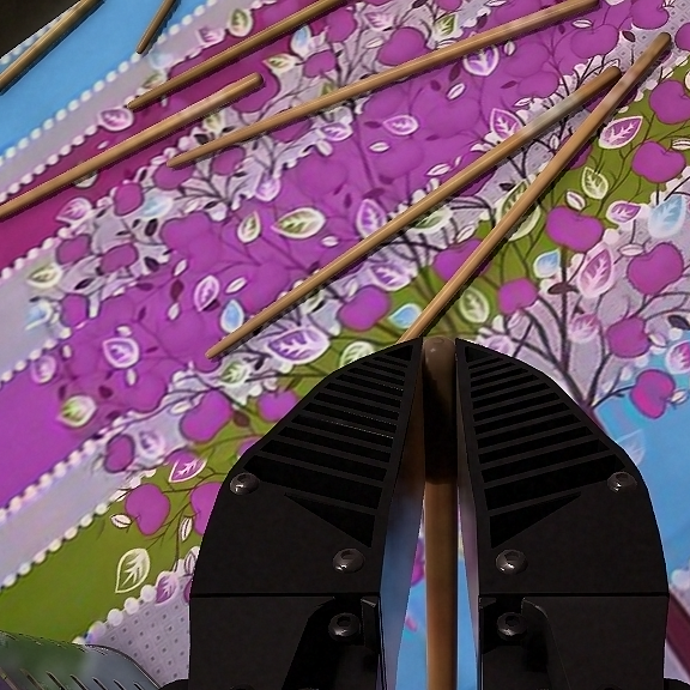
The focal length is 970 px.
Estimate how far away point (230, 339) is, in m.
0.446
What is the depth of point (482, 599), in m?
0.111
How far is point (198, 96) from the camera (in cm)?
51.6
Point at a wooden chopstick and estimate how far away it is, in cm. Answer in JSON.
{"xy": [574, 98], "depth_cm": 44.3}
